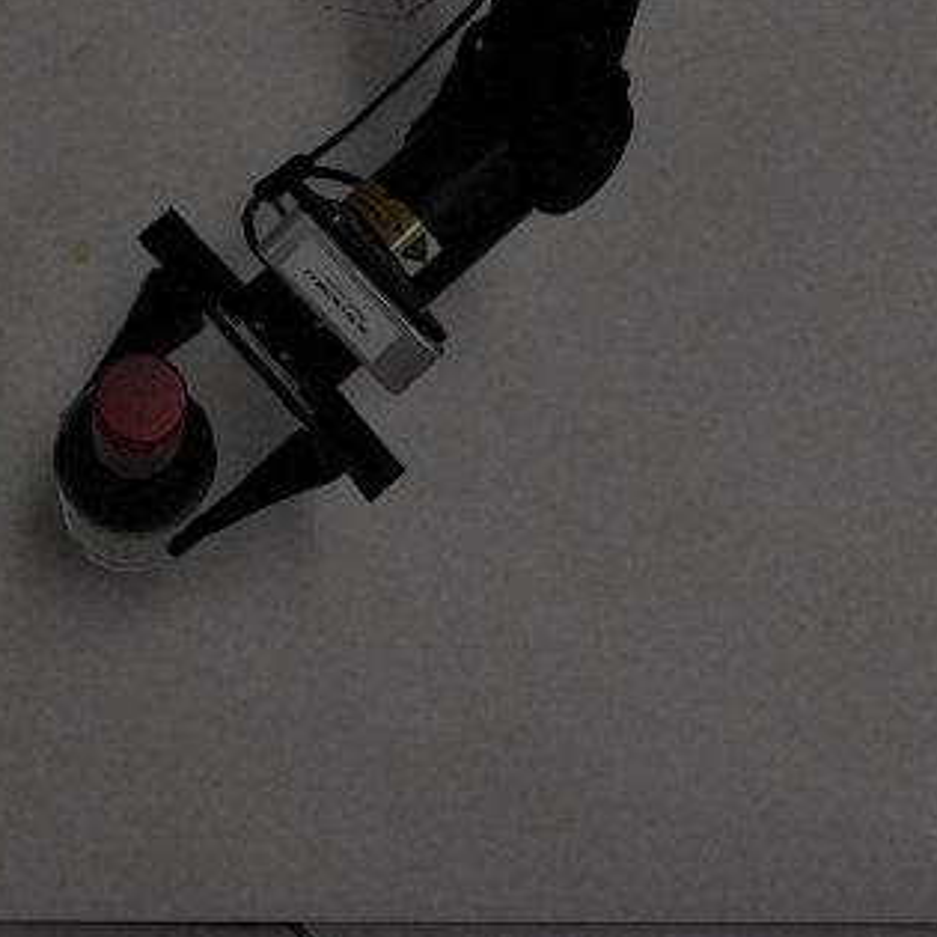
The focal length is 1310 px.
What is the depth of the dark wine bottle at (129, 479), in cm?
47.3
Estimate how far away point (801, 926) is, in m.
0.631
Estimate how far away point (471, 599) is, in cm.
66.2
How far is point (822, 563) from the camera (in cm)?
69.1
